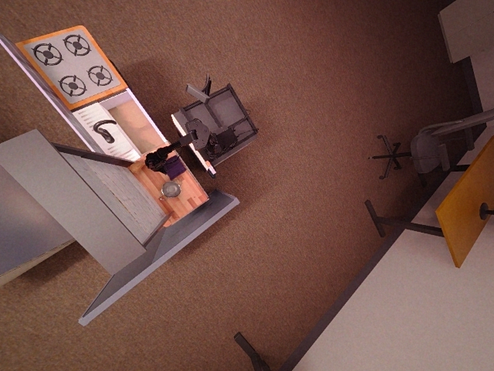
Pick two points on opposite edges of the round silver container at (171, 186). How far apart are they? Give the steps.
True size ~ 10.0 cm
Opposite edges: (162, 192), (180, 186)
Apparent size = sqrt((180 - 162)**2 + (192 - 186)**2) = 19 px
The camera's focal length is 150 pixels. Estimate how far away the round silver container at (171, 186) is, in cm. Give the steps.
Distance = focal length * true size / apparent size = 150 * 10.0 / 19 = 78.9 cm
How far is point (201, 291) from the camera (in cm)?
145.6
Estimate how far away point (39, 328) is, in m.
1.094
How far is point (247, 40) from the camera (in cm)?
155.7
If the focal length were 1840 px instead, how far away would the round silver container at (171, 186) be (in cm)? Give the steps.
Distance = focal length * true size / apparent size = 1840 * 10.0 / 19 = 968.4 cm
